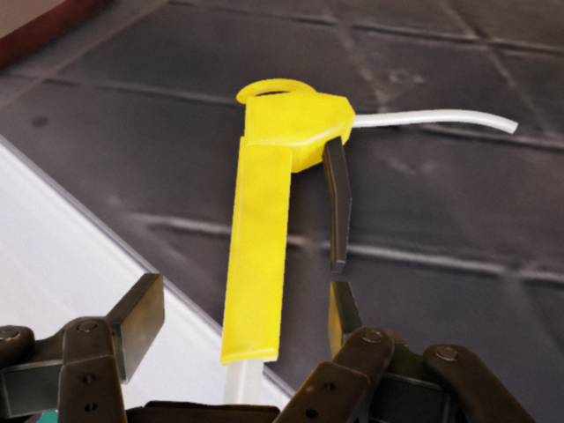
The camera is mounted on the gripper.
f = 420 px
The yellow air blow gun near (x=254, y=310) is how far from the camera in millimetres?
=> 174 mm
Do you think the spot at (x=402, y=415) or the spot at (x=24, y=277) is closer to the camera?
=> the spot at (x=402, y=415)
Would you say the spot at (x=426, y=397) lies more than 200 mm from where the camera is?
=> no
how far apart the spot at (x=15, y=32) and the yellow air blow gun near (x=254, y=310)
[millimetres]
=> 236 mm
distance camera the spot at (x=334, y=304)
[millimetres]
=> 142 mm
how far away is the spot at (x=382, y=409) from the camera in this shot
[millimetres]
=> 110 mm
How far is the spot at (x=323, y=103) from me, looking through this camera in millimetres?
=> 225 mm
